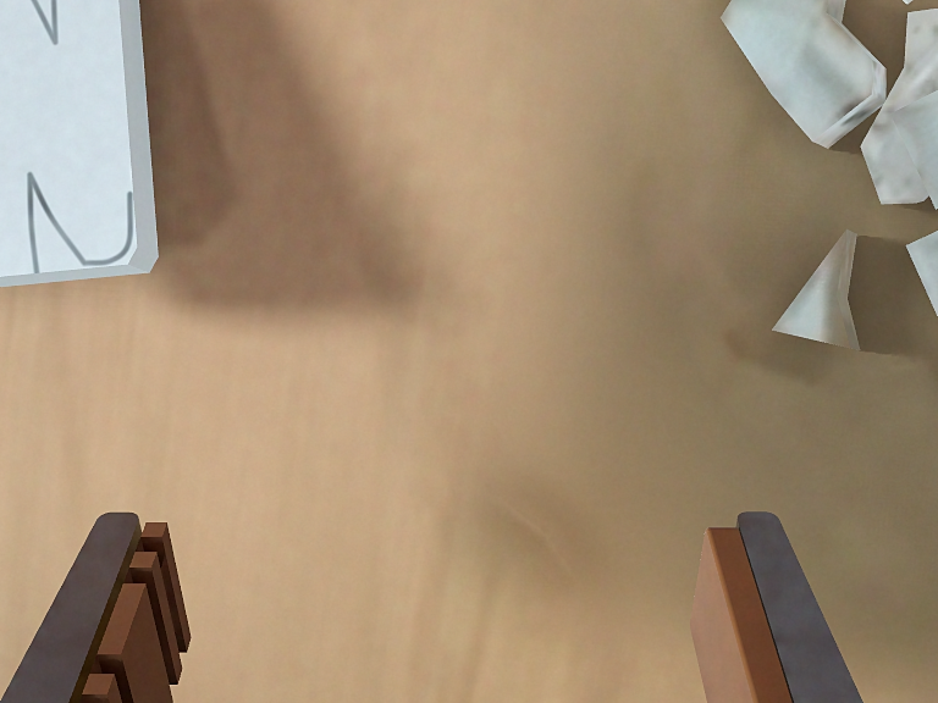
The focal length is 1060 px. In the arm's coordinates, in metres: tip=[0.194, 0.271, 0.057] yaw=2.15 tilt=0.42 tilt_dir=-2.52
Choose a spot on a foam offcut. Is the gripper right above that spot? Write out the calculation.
Foam offcut: at (778, 42)
Going straight down, the gripper lands at: (463, 370)
Gap right in the picture ≈ 0.059 m
Gap up in the picture ≈ 0.065 m
Picture right, in the arm's axes = (cos(yaw), sin(yaw)) = (cos(2.15), sin(2.15)) = (-0.547, 0.837)
Picture up, in the arm's axes = (-sin(yaw), cos(yaw)) = (-0.837, -0.547)
Move = gap right × picture right + gap up × picture up = 0.059 × (-0.547, 0.837) + 0.065 × (-0.837, -0.547) = (-0.087, 0.014) m
Target = tip + move = (0.194, 0.271) + (-0.087, 0.014) = (0.107, 0.285) m
Length of the move = √((-0.087)² + 0.014²) = 0.088 m
Lined up (within 0.02 m)? 0.088 ≥ 0.02, so no
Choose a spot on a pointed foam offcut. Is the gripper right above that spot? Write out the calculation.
Pointed foam offcut: at (820, 311)
Going straight down, the gripper lands at: (463, 370)
Gap right in the picture ≈ 0.071 m
Gap up in the picture ≈ 0.013 m
Picture right, in the arm's axes = (cos(yaw), sin(yaw)) = (cos(2.15), sin(2.15)) = (-0.547, 0.837)
Picture up, in the arm's axes = (-sin(yaw), cos(yaw)) = (-0.837, -0.547)
Move = gap right × picture right + gap up × picture up = 0.071 × (-0.547, 0.837) + 0.013 × (-0.837, -0.547) = (-0.050, 0.052) m
Target = tip + move = (0.194, 0.271) + (-0.050, 0.052) = (0.144, 0.323) m
Length of the move = √((-0.050)² + 0.052²) = 0.072 m
Lined up (within 0.02 m)? 0.072 ≥ 0.02, so no
